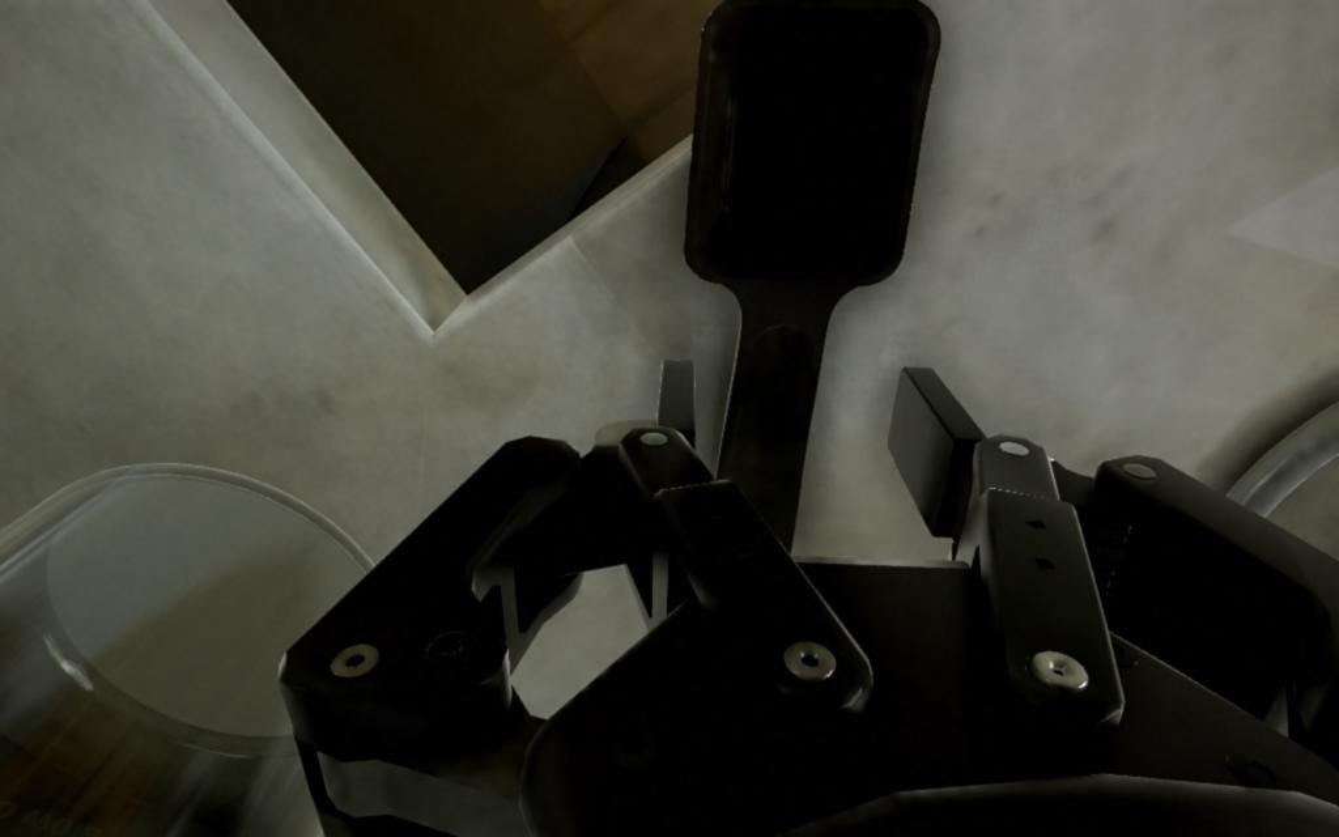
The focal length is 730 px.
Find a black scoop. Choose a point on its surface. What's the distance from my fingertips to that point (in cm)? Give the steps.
Where the fingertips would meet: at (789, 399), depth ≈ 17.2 cm
Black scoop: at (768, 216), depth ≈ 16.7 cm
Forward = object depth - fingertip depth = 16.7 - 17.2 = -0.5 cm
Right of the fingertips ≈ -0.6 cm
Down from the fingertips ≈ -4.2 cm
Distance = sqrt(forward^2 + right^2 + down^2) = sqrt((-0.5)^2 + (-0.6)^2 + (-4.2)^2) = 4.3 cm
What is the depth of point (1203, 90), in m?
0.156
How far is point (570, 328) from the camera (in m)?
0.182
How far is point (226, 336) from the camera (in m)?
0.184
